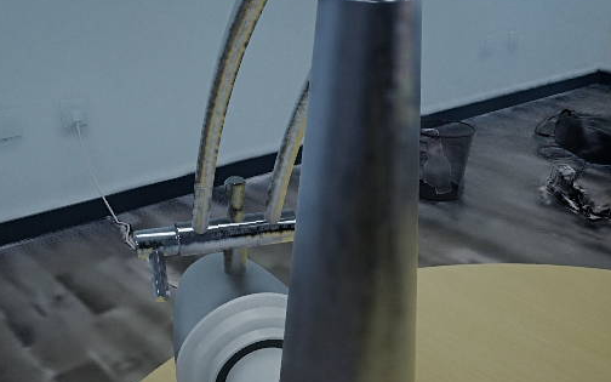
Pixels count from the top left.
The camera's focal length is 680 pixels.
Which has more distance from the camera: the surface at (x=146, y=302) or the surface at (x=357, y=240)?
surface at (x=146, y=302)
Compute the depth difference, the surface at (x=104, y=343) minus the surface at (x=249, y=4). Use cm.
151.5
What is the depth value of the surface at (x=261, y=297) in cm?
24.1
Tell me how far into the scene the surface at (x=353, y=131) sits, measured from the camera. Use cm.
11.9
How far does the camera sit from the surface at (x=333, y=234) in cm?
12.5
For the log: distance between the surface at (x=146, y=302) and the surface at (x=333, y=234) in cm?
179.7
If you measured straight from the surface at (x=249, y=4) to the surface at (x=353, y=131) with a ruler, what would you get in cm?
4.1
